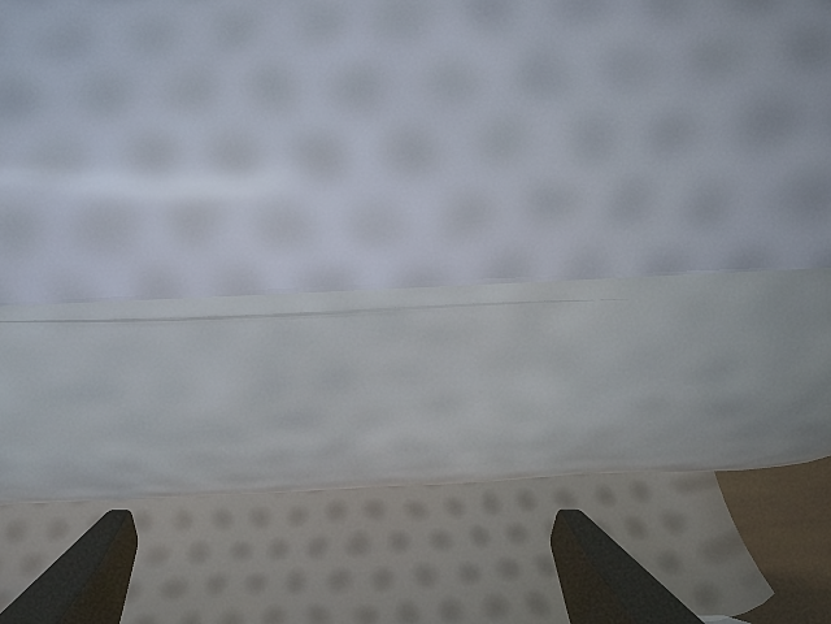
> how much to move the arm left or right and up or down so it lines up with the spot at pixel <801, 554>
Answer in m.
Right by 0.125 m, down by 0.037 m
> Is the spot at pixel <795, 501> located on the left relative to the gripper in this image?
No
> Is the spot at pixel <779, 468> inside 0.061 m of the manipulator's finger tips?
No
